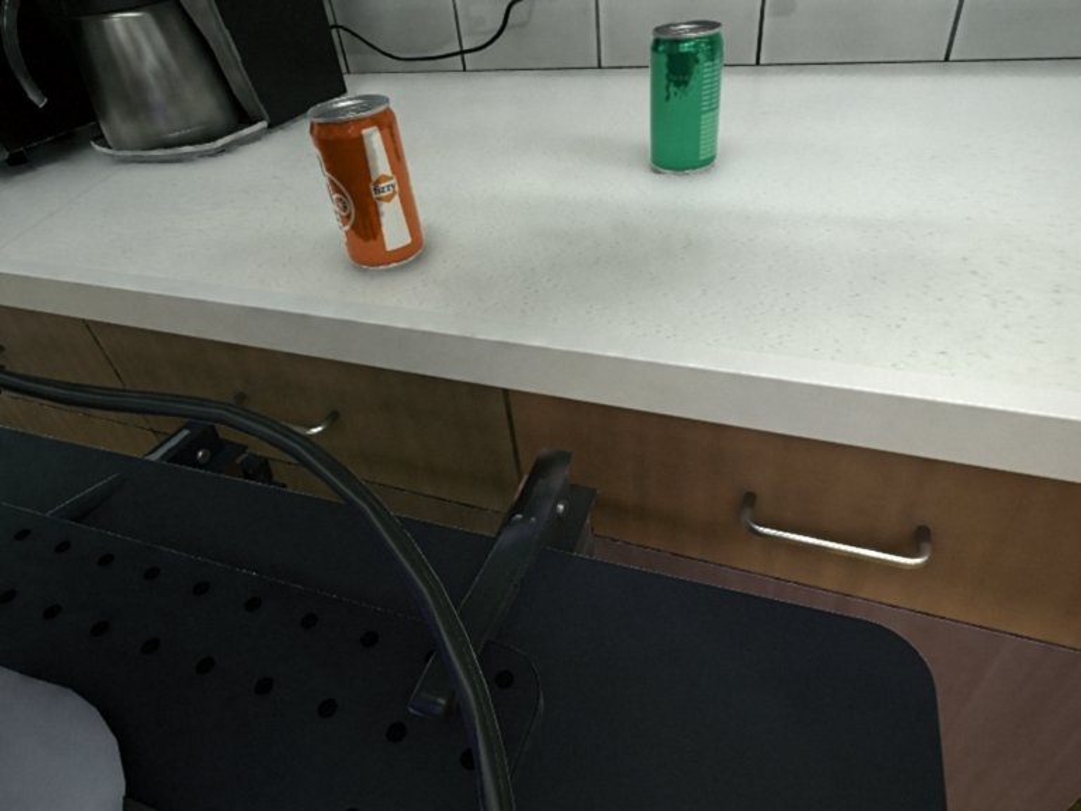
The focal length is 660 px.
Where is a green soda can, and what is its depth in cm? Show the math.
Location: (693, 109)
Edge pixels: (649, 96), (720, 96)
Span in the image = 720 − 649 = 71 px
Actual span ≈ 5.6 cm
Depth = focal length × actual span / span in the image = 660 × 5.6 / 71 = 52.1 cm
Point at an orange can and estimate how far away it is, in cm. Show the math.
Location: (372, 202)
Edge pixels: (344, 97), (396, 265)
Span in the image = √((396 − 344)² + (265 − 97)²) = 176 px
Actual span ≈ 11.7 cm
Depth = focal length × actual span / span in the image = 660 × 11.7 / 176 = 43.9 cm
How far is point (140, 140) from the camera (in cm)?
73.1
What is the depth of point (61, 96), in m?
0.778
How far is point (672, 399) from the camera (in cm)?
36.8
